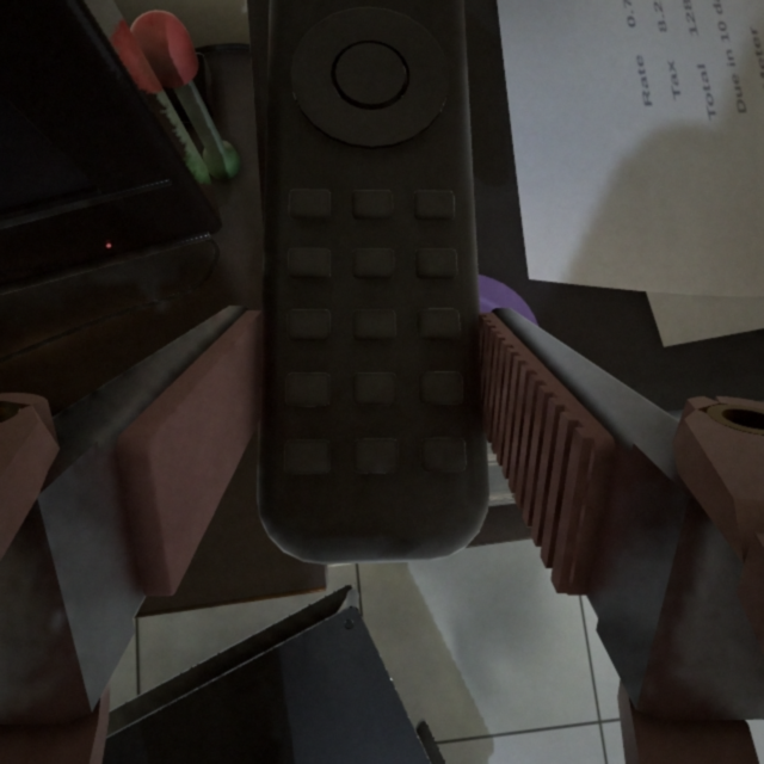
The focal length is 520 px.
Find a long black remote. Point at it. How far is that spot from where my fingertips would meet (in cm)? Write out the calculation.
Where the fingertips would meet: at (370, 356), depth ≈ 10.7 cm
Long black remote: at (392, 168), depth ≈ 10.3 cm
Ahead = object depth - fingertip depth = 10.3 - 10.7 = -0.4 cm
Right of the fingertips ≈ 0.4 cm
Down from the fingertips ≈ -3.7 cm
Total distance = sqrt(ahead^2 + right^2 + down^2) = sqrt((-0.4)^2 + 0.4^2 + (-3.7)^2) = 3.7 cm
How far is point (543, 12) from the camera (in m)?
0.174
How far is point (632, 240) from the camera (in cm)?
16.1
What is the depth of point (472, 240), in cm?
10.4
